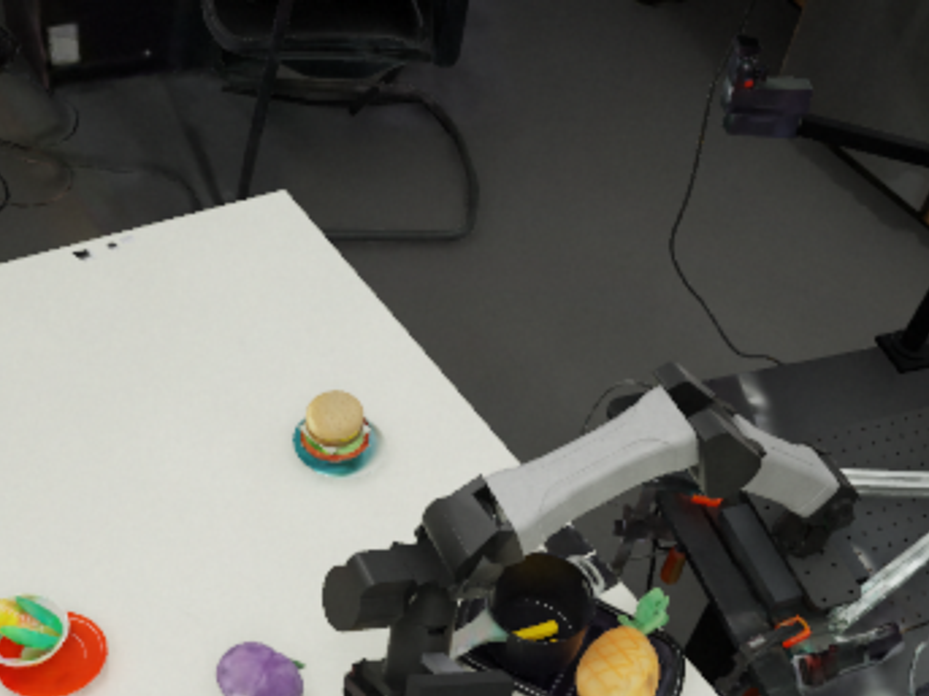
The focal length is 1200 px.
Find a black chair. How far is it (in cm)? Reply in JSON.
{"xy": [366, 52], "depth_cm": 246.1}
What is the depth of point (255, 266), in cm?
158.0
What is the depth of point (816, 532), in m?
1.39
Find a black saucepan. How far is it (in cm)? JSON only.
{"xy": [537, 583], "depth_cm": 132.5}
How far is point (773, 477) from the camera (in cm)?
121.6
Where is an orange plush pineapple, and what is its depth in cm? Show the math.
Location: (610, 662)
Edges: (580, 664), (657, 676)
Size in the image = √((657 - 580)² + (676 - 664)²) = 78 px
Actual size ≈ 8.1 cm
Depth = focal length · actual size / size in the image = 1200 · 8.1 / 78 = 124.6 cm
